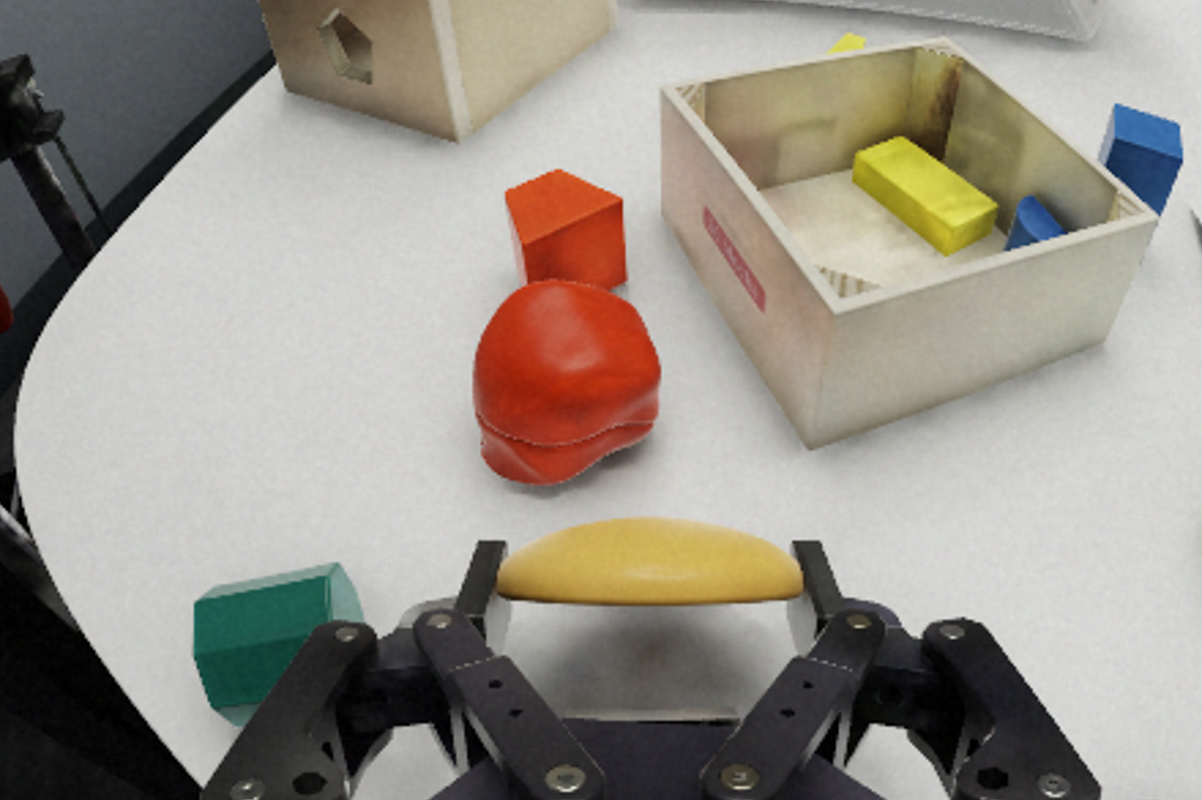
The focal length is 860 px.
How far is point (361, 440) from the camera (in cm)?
28.4
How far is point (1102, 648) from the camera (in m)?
0.221
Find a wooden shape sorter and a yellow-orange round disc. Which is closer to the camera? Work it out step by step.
Wooden shape sorter: at (441, 36), depth ≈ 35.6 cm
Yellow-orange round disc: at (687, 558), depth ≈ 16.9 cm
Depths: 16.9 < 35.6
Closer to the camera: yellow-orange round disc
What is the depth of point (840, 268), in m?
0.325
